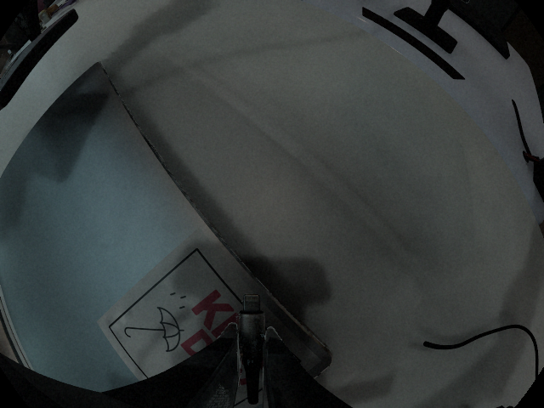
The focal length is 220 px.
Which is closest to the camera between the black cable located at column 468, row 341 and the charging plug located at column 252, row 334?
Answer:
Looks like the charging plug.
Can you tell if the surface at column 396, row 53 is closer to the camera than the surface at column 360, row 354? Reply YES or NO.
Answer:
NO
How far does the camera sit from the surface at column 461, row 245?
Answer:
Approximately 12.3 cm.
Between the surface at column 170, row 322 and the surface at column 62, row 129, which is further from where the shot was taken?
Answer:
That's the surface at column 62, row 129.
Give me the direct distance from the black cable located at column 468, row 341 to the charging plug located at column 252, row 334.
Answer:
16.8 cm
Determine whether the surface at column 405, row 50 is positioned farther from the camera than the surface at column 85, row 204. Reply YES or NO.
Answer:
YES
